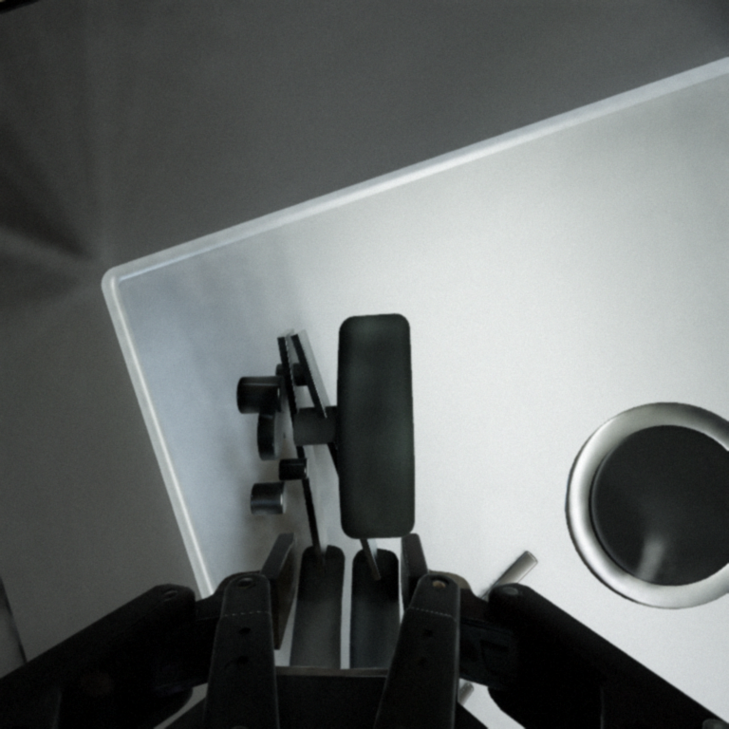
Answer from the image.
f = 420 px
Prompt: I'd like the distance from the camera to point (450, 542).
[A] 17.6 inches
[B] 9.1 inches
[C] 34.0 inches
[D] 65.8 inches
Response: [B]

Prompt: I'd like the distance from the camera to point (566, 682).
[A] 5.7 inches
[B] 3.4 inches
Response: [B]

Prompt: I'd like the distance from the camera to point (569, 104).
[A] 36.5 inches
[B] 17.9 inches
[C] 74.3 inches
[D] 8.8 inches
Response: [D]

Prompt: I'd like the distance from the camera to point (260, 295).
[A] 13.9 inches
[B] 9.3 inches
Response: [B]

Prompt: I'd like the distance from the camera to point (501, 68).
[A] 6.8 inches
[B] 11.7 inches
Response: [A]

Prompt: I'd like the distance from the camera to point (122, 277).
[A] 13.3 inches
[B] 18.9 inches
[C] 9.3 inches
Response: [C]

